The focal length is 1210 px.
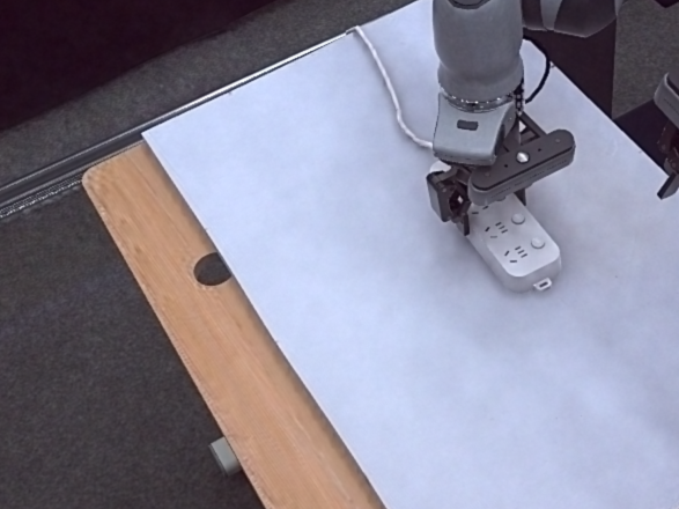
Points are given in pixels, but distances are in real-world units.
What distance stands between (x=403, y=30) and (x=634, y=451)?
0.70 meters

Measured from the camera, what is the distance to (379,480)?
48.49 inches

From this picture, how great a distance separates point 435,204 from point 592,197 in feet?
0.68

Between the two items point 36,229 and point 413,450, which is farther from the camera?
point 36,229

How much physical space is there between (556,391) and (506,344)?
3.19 inches

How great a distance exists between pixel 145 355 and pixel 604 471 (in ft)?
3.89

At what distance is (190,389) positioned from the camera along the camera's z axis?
215.5 cm

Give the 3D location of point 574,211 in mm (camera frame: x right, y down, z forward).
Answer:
(276, -51, 1418)

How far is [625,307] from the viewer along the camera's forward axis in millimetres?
1323

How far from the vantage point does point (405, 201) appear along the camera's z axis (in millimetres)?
1462

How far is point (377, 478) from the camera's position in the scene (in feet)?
4.05

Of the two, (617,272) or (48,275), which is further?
(48,275)

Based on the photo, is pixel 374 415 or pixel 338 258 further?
pixel 338 258

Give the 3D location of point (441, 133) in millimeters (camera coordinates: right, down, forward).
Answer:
(103, -122, 1226)

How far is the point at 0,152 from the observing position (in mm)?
2596

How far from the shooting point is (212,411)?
133.6 cm

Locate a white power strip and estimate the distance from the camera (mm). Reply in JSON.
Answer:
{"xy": [515, 244], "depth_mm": 1360}

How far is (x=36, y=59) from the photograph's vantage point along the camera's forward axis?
2.52 meters
